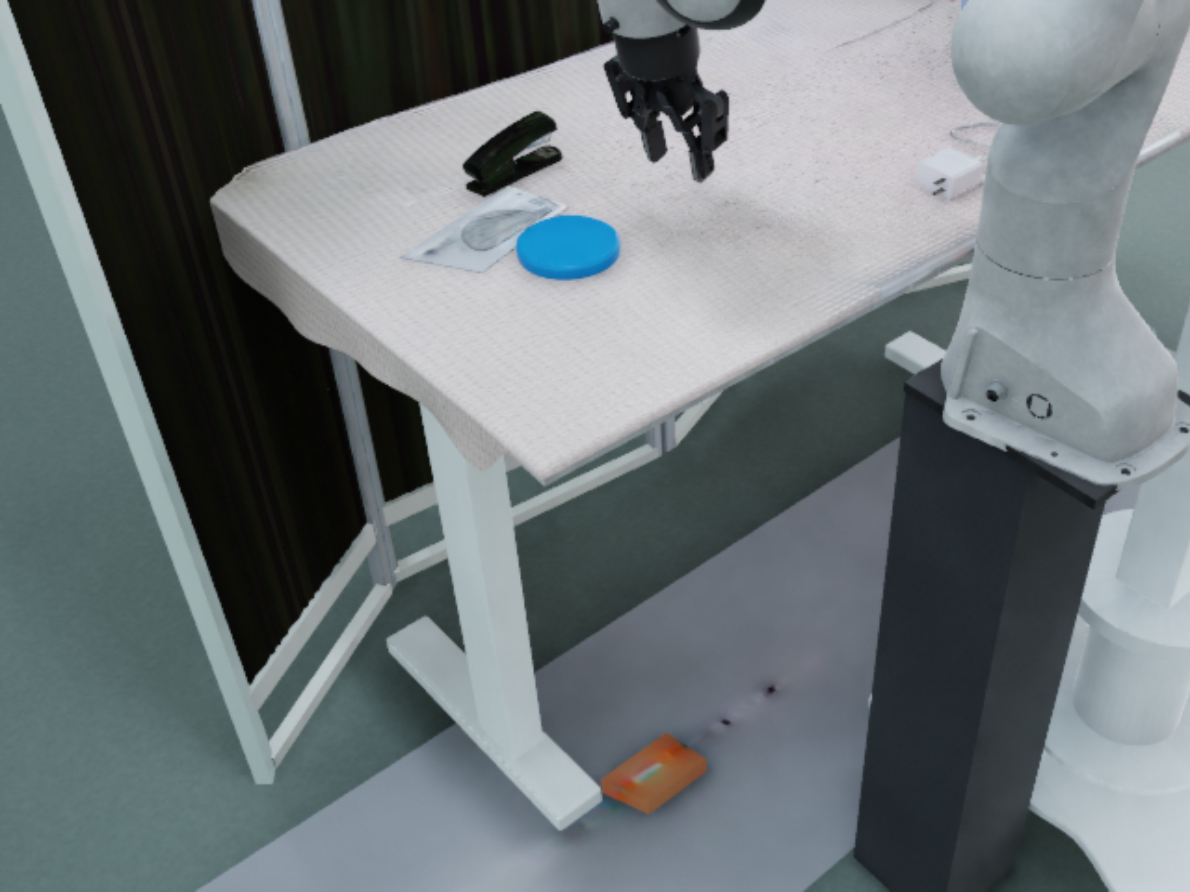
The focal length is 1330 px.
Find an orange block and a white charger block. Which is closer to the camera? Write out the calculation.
Orange block: at (672, 764), depth ≈ 172.8 cm
White charger block: at (964, 171), depth ≈ 140.6 cm
Depths: 140.6 < 172.8
Closer to the camera: white charger block
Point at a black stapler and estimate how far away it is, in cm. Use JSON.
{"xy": [489, 173], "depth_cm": 141.0}
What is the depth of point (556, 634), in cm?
194.2
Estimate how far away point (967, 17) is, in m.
0.885
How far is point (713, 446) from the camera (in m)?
2.267
